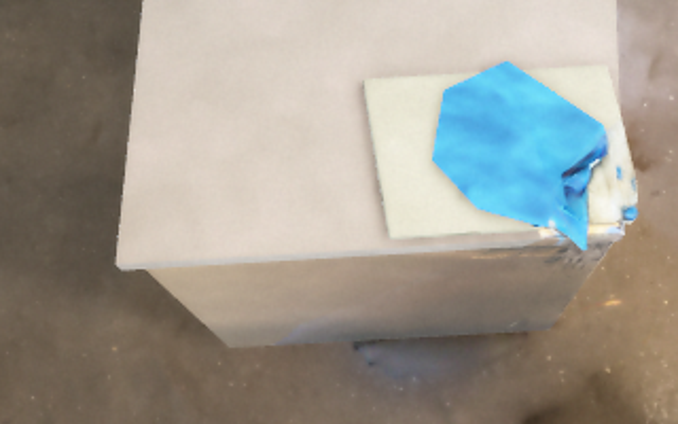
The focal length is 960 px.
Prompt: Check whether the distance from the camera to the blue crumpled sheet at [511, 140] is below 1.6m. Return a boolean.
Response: True

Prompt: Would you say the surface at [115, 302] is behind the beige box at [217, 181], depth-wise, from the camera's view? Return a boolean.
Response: True

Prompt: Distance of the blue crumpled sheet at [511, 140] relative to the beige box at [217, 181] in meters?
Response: About 0.36m

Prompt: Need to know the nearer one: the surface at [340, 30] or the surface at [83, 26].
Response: The surface at [340, 30]

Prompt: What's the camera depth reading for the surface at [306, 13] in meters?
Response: About 1.25m

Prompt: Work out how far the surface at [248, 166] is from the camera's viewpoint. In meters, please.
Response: About 1.19m

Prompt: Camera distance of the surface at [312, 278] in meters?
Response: About 1.30m

